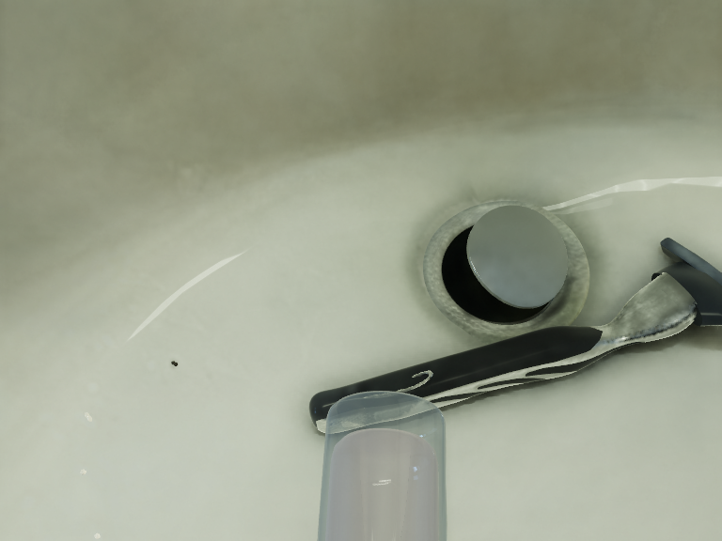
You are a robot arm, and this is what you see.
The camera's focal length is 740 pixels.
Input: What distance is the shaving razor at (x=687, y=282) from the camera at? Give it in millimetres. Digits only.
Output: 223
Input: Which one's further back, the spot at pixel (x=714, y=434) or the spot at pixel (x=265, y=213)?
Output: spot at pixel (x=265, y=213)
Input: Work out how far the shaving razor at (x=687, y=282) is from the spot at pixel (x=585, y=27). Give it in millimetres. Digits only.
Output: 84
Input: Quick one: the spot at pixel (x=663, y=188) nearer the lens than the spot at pixel (x=644, y=420)? (yes/no)
Output: no
Input: I'm checking: the spot at pixel (x=585, y=27) further than 100 mm from the camera? (yes/no)
Output: yes
Input: How far from the camera would you say the spot at pixel (x=459, y=259) is? Give it in millimetres. Digits only.
Output: 254
Input: How distant is the spot at pixel (x=459, y=259) from the spot at pixel (x=663, y=188)? Give it in millimetres. Digits only.
Output: 73
